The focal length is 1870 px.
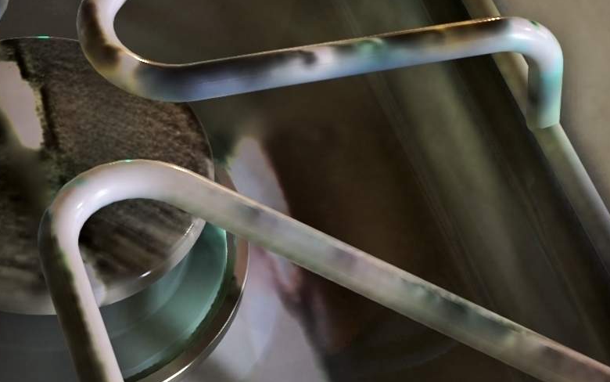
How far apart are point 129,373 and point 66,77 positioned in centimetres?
5.9

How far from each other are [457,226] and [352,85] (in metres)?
0.045

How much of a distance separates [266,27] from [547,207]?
8.6 cm

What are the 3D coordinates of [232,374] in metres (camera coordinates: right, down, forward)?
(-0.014, 0.035, 0.358)

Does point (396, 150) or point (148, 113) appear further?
point (396, 150)

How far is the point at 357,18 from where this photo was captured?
42.0 cm

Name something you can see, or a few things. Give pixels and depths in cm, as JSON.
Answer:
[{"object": "grate", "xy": [217, 74], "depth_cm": 33.2}]

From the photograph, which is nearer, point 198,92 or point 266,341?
point 198,92

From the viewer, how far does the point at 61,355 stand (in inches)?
13.57

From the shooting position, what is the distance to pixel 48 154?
0.346 m

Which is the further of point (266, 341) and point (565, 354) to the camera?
point (266, 341)

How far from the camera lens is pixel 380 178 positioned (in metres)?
0.396

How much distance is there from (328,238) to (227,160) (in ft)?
0.278

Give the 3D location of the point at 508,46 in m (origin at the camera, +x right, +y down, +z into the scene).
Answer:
(0.038, -0.027, 0.349)

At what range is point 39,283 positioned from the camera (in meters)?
0.330

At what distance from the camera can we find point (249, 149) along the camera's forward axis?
15.60 inches

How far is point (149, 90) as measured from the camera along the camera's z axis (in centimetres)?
33.0

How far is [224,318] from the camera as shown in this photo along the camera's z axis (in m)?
0.359
